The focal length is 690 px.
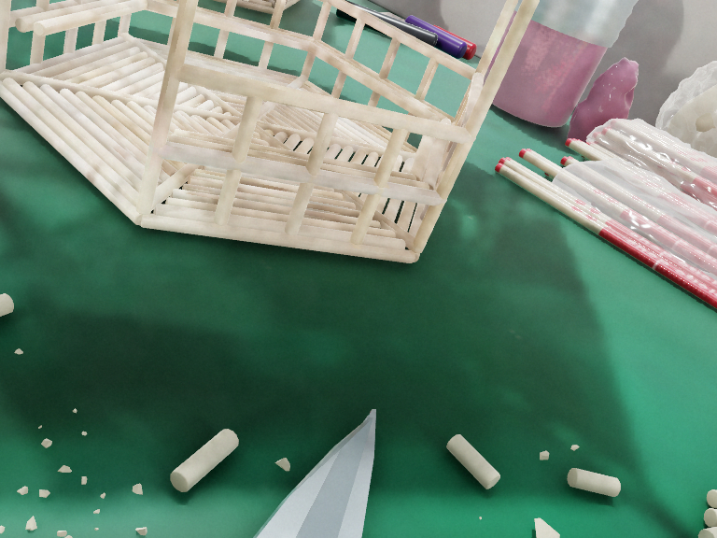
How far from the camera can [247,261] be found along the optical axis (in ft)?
0.663

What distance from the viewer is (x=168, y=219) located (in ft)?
0.646

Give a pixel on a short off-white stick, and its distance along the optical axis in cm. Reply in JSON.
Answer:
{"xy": [217, 451], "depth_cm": 13.2}

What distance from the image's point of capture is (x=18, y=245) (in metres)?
0.170

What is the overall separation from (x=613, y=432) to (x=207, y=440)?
0.377ft

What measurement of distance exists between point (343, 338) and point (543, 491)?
0.062m

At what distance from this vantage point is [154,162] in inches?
7.25

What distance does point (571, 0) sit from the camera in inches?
16.61

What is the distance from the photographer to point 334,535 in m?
0.120

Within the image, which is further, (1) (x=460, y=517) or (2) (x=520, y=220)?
(2) (x=520, y=220)

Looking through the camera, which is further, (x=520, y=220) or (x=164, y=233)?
(x=520, y=220)

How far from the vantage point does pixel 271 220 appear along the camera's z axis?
0.694ft

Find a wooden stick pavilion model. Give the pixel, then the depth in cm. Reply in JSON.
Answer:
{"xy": [151, 108], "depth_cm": 25.2}

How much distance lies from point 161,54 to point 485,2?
36.4cm

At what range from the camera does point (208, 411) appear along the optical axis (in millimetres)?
147

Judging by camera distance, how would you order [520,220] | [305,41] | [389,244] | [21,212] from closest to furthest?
[21,212]
[389,244]
[520,220]
[305,41]

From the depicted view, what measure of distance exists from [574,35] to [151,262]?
33.9cm

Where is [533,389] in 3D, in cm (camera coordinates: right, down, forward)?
(4.9, 3.4, 19.9)

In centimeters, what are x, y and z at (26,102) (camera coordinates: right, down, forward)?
(-11.0, -5.5, 22.4)
